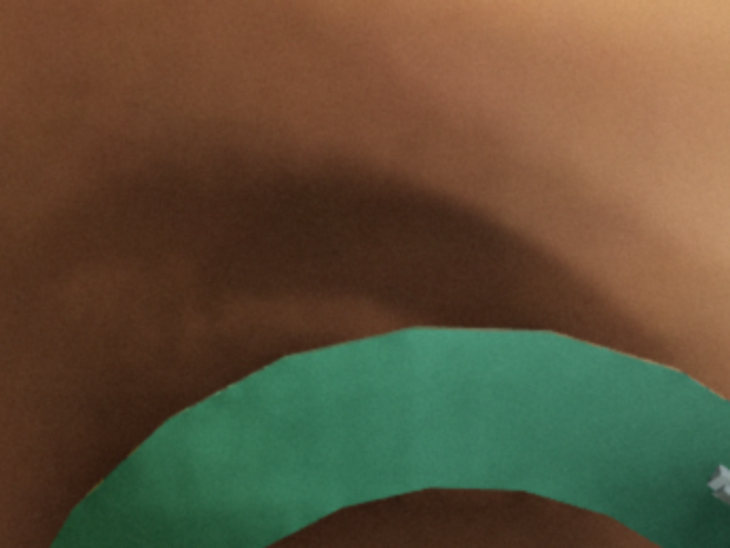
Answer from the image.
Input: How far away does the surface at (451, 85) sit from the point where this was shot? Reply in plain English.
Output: The surface at (451, 85) sits about 11.8 cm away.
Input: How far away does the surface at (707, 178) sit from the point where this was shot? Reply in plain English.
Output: The surface at (707, 178) sits about 11.8 cm away.
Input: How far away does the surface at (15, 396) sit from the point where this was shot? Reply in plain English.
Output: The surface at (15, 396) sits about 12.1 cm away.
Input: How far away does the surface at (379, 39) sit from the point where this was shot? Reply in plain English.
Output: The surface at (379, 39) sits about 11.8 cm away.
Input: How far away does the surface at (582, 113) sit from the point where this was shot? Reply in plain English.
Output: The surface at (582, 113) sits about 11.8 cm away.
